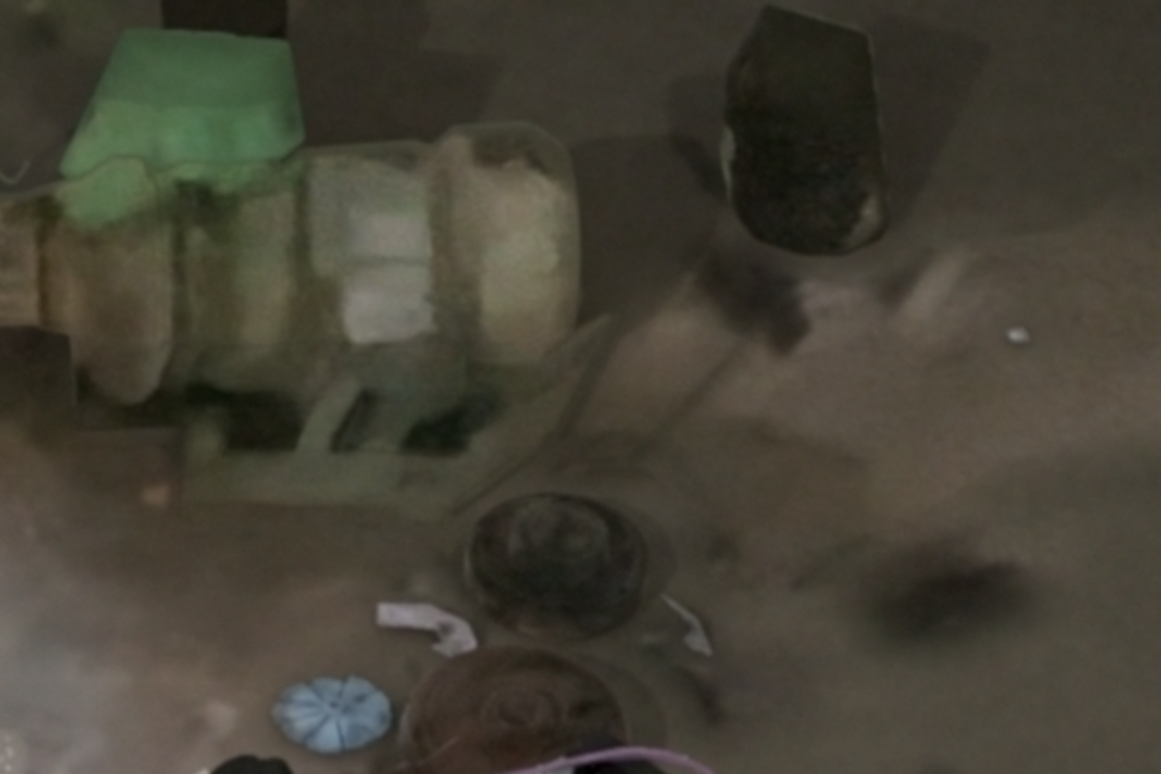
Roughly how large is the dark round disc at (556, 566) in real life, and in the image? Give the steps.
Actual size ≈ 18.4 cm
Edge pixels: (465, 566), (649, 566)
Size in the image = 649 - 465 = 184 px
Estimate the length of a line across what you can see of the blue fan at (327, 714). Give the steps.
Actual size ≈ 11.1 cm
Edge pixels: (274, 718), (388, 711)
Size in the image = sqrt((388 - 274)^2 + (718 - 711)^2) = 114 px
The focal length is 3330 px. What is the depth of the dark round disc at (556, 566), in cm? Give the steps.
Distance = focal length * actual size / size in the image = 3330 * 18.4 / 184 = 333.0 cm
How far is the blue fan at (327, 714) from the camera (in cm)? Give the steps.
Distance = focal length * actual size / size in the image = 3330 * 11.1 / 114 = 324.2 cm
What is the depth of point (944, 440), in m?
3.555
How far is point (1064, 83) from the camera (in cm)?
404.1
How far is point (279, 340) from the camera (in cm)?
346.1
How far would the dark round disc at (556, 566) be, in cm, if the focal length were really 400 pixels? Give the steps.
Distance = focal length * actual size / size in the image = 400 * 18.4 / 184 = 40.0 cm
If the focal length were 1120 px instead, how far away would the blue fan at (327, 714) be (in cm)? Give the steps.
Distance = focal length * actual size / size in the image = 1120 * 11.1 / 114 = 109.1 cm
